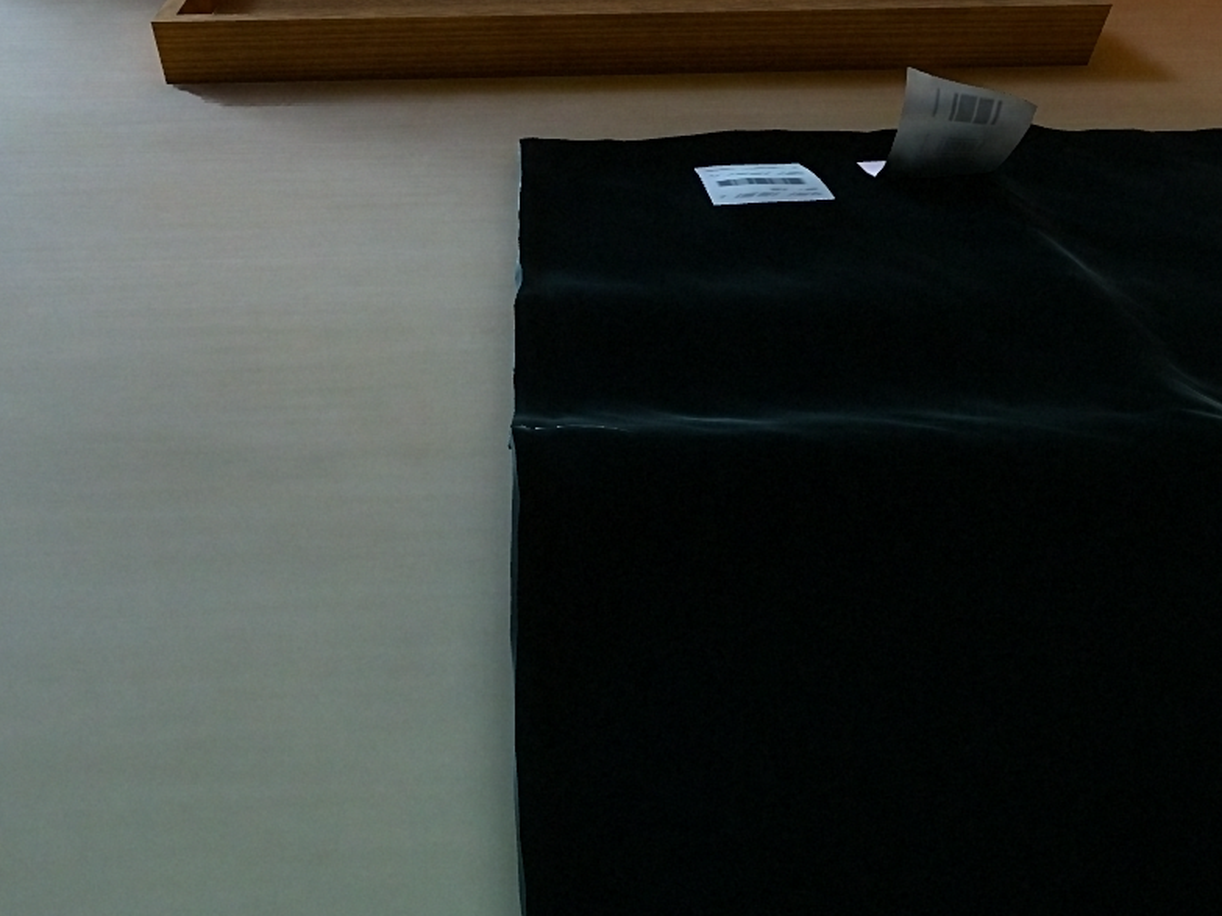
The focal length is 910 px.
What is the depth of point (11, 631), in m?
0.174
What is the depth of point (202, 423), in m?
0.219
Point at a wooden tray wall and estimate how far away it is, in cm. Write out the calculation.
Pixel: (902, 24)
Endpoints: (157, 49), (1100, 32)
Size in pixels = sqrt((1100 - 157)**2 + (49 - 32)**2) = 943 px
True size ~ 39.0 cm
Depth = focal length * true size / size in pixels = 910 * 39.0 / 943 = 37.6 cm
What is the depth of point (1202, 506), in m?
0.184
